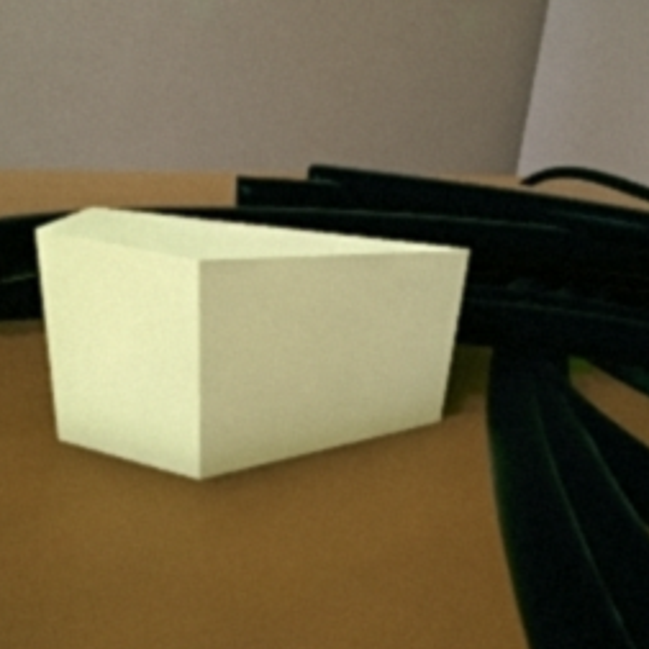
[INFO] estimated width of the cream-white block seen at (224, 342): 0.039 m.
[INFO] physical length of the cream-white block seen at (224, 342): 0.066 m.
